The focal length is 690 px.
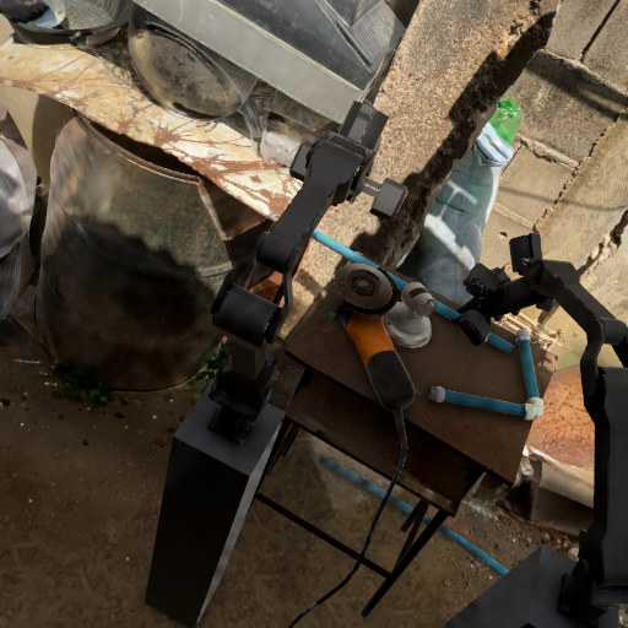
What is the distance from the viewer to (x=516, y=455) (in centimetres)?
125.2

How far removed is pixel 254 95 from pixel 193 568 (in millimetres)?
1060

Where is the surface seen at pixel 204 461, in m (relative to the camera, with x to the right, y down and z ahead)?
(-0.179, 0.241, 1.129)

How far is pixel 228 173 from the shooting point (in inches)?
56.33

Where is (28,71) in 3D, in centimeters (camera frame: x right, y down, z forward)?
(-60.9, -51.7, 147.7)

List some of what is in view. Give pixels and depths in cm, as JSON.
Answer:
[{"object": "folded cardboard sheet", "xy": [579, 478], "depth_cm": 193.0}, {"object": "long blue pipe", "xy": [504, 572], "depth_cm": 202.8}]

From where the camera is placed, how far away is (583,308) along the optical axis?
110.3cm

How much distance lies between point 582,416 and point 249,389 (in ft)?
4.463

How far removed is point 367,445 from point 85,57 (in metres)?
1.044

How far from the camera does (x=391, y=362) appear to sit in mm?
1235

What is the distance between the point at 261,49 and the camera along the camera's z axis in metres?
1.290

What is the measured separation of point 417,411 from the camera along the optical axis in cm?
126.2

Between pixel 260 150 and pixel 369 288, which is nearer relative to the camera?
pixel 369 288

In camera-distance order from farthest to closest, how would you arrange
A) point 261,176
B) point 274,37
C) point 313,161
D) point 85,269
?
point 85,269 → point 261,176 → point 274,37 → point 313,161

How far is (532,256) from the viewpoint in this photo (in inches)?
50.15

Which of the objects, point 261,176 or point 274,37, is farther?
point 261,176

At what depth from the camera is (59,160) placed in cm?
158.6

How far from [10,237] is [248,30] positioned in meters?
0.872
